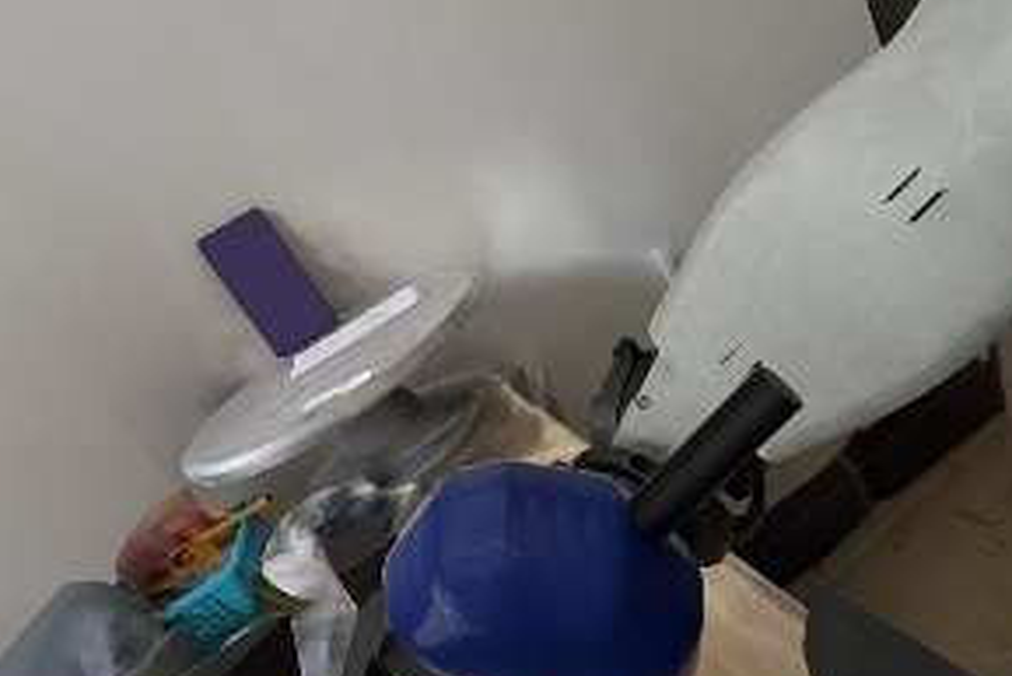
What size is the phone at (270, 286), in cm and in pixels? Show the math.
True size ≈ 17.1 cm
Endpoints: (226, 224), (311, 342)
Size in pixels = sqrt((311 - 226)^2 + (342 - 224)^2) = 145 px
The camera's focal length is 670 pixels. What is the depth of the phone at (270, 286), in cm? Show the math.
Distance = focal length * true size / size in pixels = 670 * 17.1 / 145 = 79.0 cm
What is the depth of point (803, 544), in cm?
125.1
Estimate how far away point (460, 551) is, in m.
0.086
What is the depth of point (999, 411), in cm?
140.3
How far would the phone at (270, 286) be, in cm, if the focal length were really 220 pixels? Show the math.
Distance = focal length * true size / size in pixels = 220 * 17.1 / 145 = 25.9 cm
